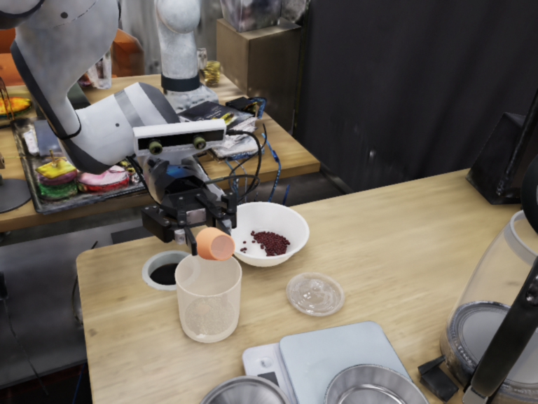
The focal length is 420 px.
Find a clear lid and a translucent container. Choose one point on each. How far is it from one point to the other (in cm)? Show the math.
Clear lid: pixel (321, 290), depth ≈ 64.1 cm
Translucent container: pixel (223, 321), depth ≈ 56.1 cm
Gap across the image ≈ 14.4 cm
Depth gap = 64.1 - 56.1 = 8.0 cm
Total distance = √(gap across the image² + depth gap²) = √(14.4² + 8.0²) = 16.5 cm
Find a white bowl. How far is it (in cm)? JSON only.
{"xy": [261, 217], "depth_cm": 78.9}
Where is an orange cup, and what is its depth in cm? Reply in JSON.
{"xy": [221, 243], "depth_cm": 48.0}
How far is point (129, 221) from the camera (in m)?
1.912
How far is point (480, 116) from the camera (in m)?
1.461
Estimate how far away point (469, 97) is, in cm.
149.3
